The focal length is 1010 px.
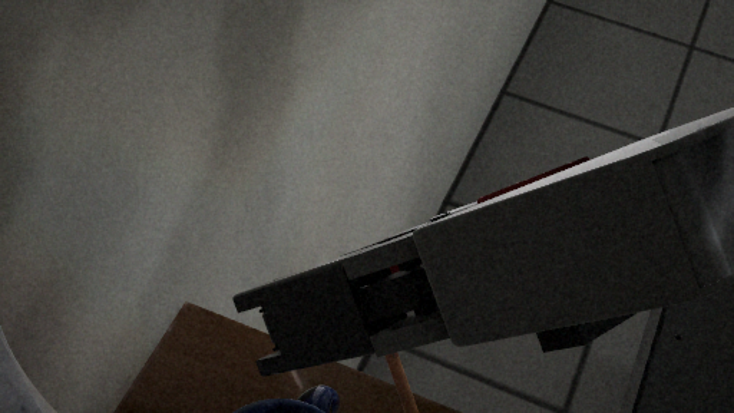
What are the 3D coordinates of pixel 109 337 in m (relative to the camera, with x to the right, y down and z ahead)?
(-0.163, 0.083, 0.639)

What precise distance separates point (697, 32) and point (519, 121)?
1.639ft

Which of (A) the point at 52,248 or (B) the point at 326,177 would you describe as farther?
(B) the point at 326,177

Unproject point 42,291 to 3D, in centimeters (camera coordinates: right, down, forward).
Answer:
(-17.2, 4.5, 53.5)

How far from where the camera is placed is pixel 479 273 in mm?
341

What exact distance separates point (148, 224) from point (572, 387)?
1082 mm

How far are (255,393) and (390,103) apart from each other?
1.714ft

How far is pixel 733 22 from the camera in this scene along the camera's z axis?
7.119ft

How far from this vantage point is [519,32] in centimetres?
195.3

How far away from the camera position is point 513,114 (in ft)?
6.397

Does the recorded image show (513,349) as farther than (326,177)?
Yes

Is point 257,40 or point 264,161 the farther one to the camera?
point 264,161

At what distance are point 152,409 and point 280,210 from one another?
10.06 inches

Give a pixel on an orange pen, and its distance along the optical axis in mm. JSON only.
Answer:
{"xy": [404, 389], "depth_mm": 527}

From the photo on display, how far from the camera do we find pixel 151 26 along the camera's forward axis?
21.43 inches

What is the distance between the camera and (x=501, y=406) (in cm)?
154.6

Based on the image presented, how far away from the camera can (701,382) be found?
3.719ft

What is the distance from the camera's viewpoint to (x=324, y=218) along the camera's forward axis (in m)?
1.052
